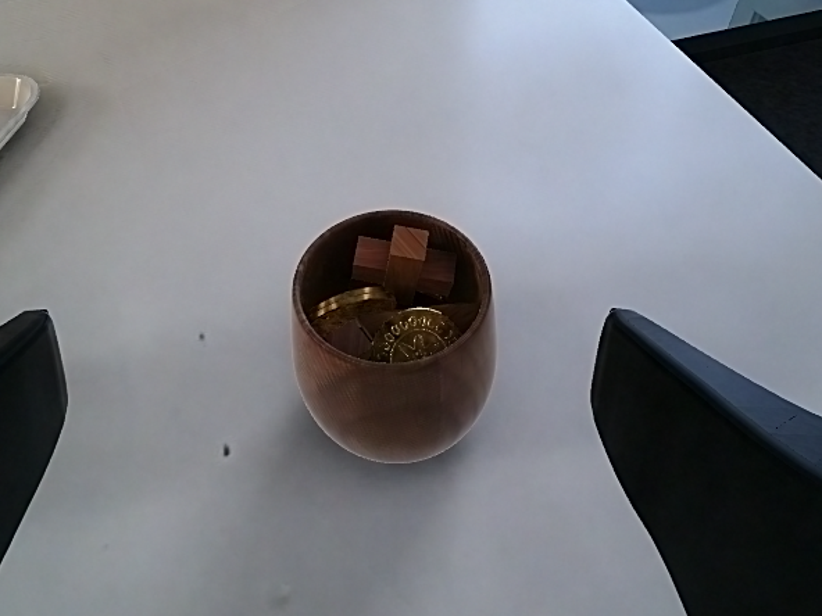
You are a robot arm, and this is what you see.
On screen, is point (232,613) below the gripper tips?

yes

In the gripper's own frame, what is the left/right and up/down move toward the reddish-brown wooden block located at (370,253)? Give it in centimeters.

right 1.4 cm, down 3.3 cm

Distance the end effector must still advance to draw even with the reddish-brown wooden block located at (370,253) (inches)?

4.2 in

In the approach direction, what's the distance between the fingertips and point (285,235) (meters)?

0.209 m

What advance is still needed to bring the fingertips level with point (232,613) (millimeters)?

51 mm

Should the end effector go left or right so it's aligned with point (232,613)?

left

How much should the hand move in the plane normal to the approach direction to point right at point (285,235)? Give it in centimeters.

left 2.3 cm, down 7.4 cm

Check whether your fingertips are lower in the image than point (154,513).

no

